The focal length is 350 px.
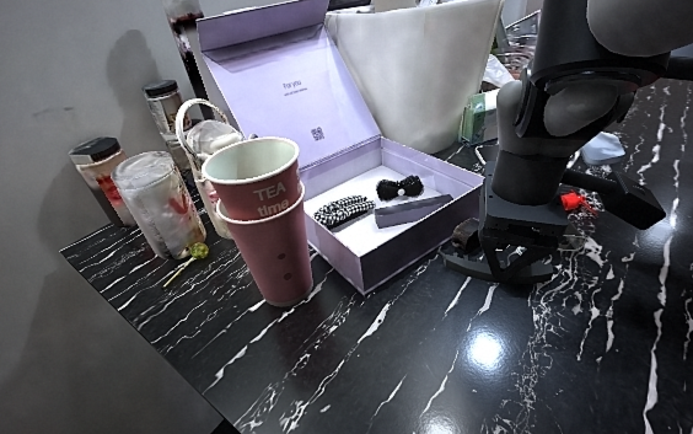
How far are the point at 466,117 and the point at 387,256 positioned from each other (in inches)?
14.98

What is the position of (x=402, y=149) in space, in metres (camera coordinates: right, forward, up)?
(0.093, 0.583, 0.113)

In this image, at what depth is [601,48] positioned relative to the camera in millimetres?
177

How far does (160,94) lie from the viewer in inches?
22.36

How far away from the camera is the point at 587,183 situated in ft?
1.024

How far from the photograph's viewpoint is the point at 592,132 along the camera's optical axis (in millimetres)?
242

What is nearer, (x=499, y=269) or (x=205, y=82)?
(x=499, y=269)

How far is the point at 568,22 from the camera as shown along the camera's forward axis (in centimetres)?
18.6

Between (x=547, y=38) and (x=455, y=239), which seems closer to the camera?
(x=547, y=38)

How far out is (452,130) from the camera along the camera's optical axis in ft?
2.166

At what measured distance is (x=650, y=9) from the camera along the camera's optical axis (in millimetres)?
135

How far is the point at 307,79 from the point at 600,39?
18.80 inches

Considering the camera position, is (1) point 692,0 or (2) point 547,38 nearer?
(1) point 692,0

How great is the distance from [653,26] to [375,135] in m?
0.484

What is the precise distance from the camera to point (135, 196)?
16.84 inches

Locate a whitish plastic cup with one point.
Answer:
[157,175]

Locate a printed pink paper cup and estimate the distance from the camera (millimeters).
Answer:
(257, 187), 296 millimeters

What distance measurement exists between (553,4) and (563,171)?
0.151m

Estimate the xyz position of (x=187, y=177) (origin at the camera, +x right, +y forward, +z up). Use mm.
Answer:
(-304, 652, 75)

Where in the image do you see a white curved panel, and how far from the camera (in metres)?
(402, 65), 0.552 metres
